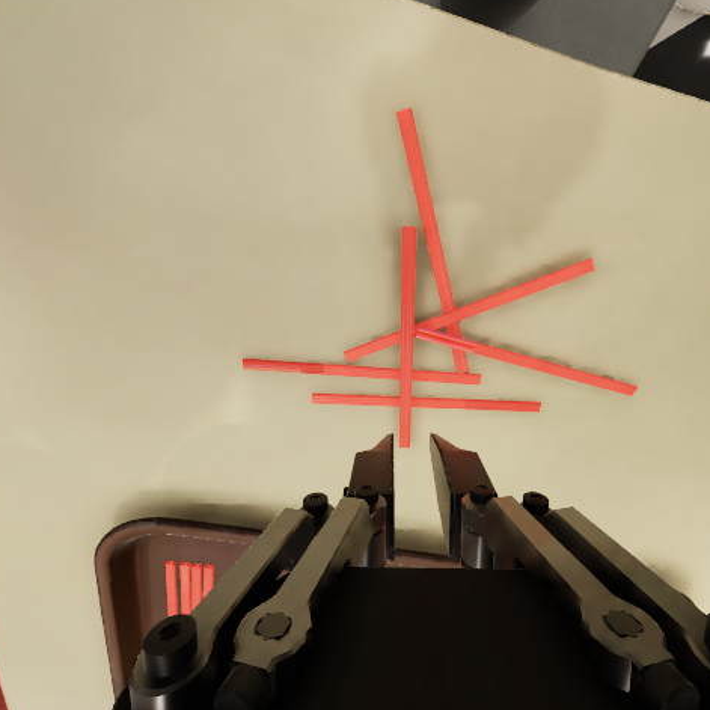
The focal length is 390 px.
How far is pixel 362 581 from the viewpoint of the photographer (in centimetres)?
7.8

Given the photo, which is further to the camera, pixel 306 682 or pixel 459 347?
pixel 459 347

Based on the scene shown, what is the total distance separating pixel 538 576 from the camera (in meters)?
0.073

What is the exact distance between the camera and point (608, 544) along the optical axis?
0.242 ft

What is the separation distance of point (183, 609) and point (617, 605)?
1.128 feet

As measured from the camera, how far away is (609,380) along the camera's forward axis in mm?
202

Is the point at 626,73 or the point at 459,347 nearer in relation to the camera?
the point at 459,347

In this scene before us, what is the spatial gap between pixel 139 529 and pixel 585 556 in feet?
0.849

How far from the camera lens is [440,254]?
0.178 m

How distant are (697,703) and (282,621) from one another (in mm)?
56

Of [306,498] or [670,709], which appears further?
[306,498]

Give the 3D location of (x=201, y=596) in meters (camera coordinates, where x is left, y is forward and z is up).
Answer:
(0.110, 0.315, -0.175)

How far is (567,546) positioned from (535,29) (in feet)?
2.518

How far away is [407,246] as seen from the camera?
6.77 inches

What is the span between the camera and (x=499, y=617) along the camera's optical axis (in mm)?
68

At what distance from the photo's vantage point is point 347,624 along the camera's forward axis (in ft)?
0.226

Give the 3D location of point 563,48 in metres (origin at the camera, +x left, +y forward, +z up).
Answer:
(-0.336, 0.561, 0.492)
